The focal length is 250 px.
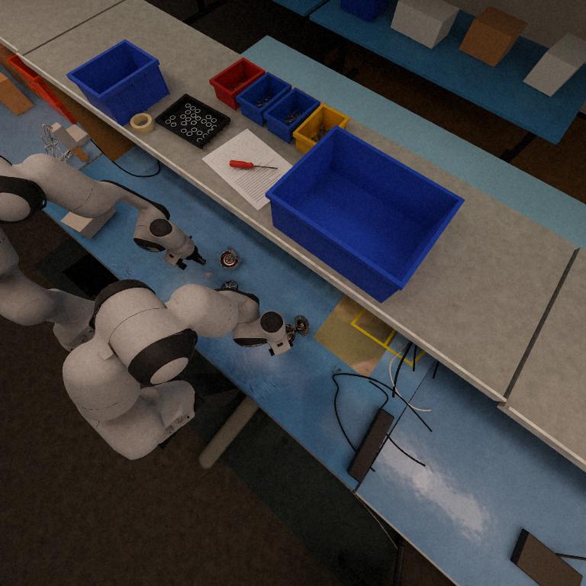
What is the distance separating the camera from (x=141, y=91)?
2.913 feet

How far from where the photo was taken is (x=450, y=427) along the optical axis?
1.035m

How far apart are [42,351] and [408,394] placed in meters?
2.517

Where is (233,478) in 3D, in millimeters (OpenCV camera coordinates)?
(-389, 1221, 1625)

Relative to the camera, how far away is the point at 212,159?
0.866m

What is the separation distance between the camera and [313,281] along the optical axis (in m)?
1.232

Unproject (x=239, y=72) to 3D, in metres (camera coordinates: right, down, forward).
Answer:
(-0.207, -0.861, 0.967)

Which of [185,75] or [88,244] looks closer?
[185,75]

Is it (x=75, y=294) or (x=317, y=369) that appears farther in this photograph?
(x=75, y=294)

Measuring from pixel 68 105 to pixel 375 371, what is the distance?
6.128 ft

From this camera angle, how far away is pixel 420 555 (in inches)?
59.58

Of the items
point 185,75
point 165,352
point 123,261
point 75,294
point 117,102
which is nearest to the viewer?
point 165,352

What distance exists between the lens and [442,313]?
0.704 metres

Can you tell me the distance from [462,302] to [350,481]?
0.800 meters

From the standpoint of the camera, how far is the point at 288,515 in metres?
1.567

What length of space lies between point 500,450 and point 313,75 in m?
2.375

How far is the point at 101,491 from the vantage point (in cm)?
159.3
